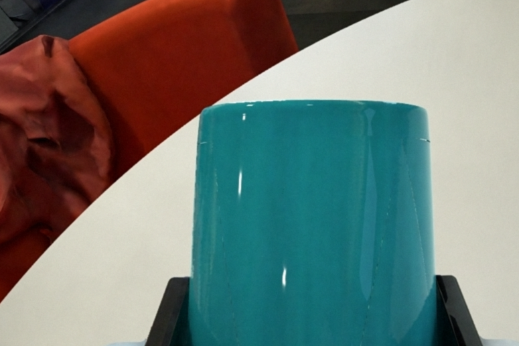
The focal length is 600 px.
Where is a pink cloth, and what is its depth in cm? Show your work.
Location: (9, 147)
Edges: (0, 55), (0, 244)
Span in pixels = 244 - 55 = 189 px
Physical span ≈ 33.9 cm
Depth = focal length · physical span / span in pixels = 600 · 33.9 / 189 = 107.6 cm
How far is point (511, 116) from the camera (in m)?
0.436
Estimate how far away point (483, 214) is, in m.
0.385
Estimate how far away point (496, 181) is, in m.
0.399
